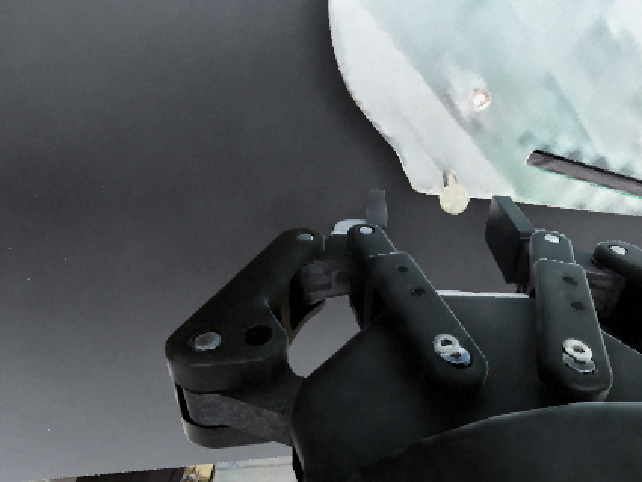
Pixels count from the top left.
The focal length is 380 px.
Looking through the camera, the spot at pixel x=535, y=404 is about 6.6 centimetres away.
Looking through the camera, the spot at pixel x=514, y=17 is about 14.3 centimetres away.
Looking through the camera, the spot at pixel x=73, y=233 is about 29.5 centimetres away.
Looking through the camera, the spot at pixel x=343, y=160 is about 22.3 centimetres away.
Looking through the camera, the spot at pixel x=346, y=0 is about 15.2 centimetres away.
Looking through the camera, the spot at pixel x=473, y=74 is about 16.0 centimetres away.
